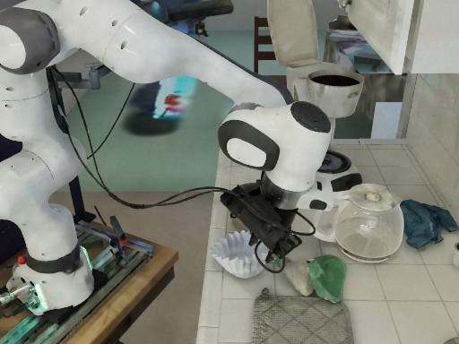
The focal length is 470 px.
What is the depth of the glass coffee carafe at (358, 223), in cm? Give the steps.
Actual size ~ 17.3 cm
Edges: (342, 251), (381, 185)
Size in pixels = sqrt((381 - 342)**2 + (251 - 185)**2) = 77 px
Distance = focal length * actual size / size in pixels = 470 * 17.3 / 77 = 105.6 cm
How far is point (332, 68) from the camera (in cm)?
130.3
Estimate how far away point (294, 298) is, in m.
0.950
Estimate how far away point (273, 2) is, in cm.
131.4
